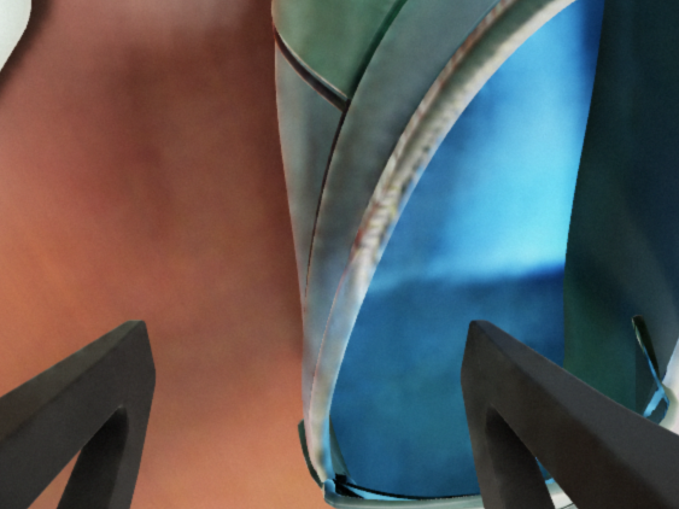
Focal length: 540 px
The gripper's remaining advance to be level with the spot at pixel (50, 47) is 3 in.
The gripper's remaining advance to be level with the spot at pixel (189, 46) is 3 in.
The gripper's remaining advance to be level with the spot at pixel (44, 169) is 3 in.
